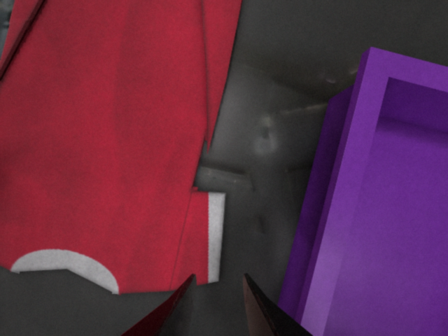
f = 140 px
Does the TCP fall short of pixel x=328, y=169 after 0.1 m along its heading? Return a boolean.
False
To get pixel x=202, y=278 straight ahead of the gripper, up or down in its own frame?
Down.
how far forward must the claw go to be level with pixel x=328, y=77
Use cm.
About 14.2 cm.
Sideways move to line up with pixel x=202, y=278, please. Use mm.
Left: 24 mm.
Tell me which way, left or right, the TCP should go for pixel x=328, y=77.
Right.
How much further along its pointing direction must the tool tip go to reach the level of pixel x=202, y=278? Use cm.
About 4.8 cm.
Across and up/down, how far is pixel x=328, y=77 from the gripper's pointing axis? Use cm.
Right: 14.2 cm, then up: 15.8 cm.
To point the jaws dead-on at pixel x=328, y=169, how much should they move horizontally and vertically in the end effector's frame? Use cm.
Right: 12.0 cm, then up: 5.3 cm.
